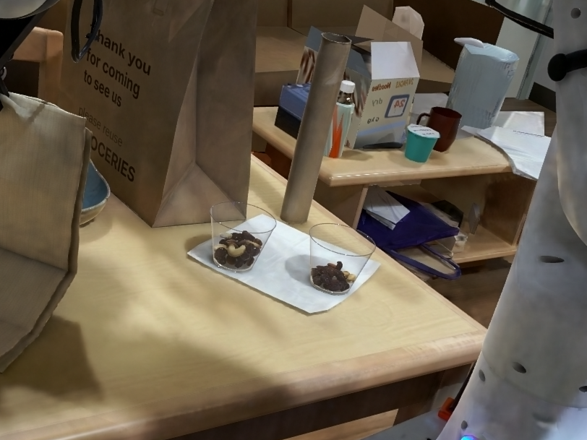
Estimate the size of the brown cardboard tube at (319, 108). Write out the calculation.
Actual size: about 28.0 cm
Edges: (292, 223), (337, 34)
Size in pixels = sqrt((337 - 292)^2 + (223 - 34)^2) = 194 px
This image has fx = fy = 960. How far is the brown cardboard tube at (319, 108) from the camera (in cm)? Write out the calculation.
Distance = focal length * actual size / size in pixels = 960 * 28.0 / 194 = 138.6 cm
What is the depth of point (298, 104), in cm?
270.7
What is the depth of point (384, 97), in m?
2.723
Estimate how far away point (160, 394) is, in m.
0.989
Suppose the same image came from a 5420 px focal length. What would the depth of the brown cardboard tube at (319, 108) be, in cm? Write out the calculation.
Distance = focal length * actual size / size in pixels = 5420 * 28.0 / 194 = 782.3 cm
